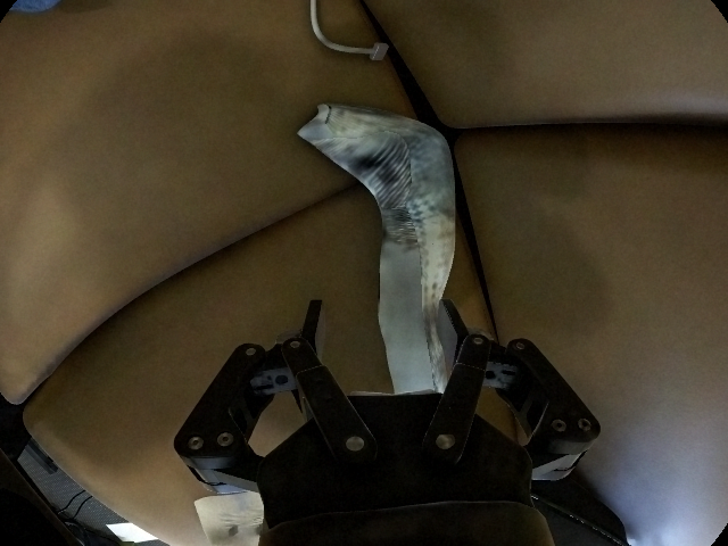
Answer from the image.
pre-approach end effector alignment for the point at (196, 216): 117 mm left, 51 mm up
jaw alignment to the point at (222, 139): 97 mm left, 98 mm up
the white cable camera depth: 179 mm
pre-approach end effector alignment for the point at (284, 209): 62 mm left, 47 mm up
the white cable up/down from approach axis (gripper frame): 158 mm up
axial distance tip to the point at (196, 216): 22 mm
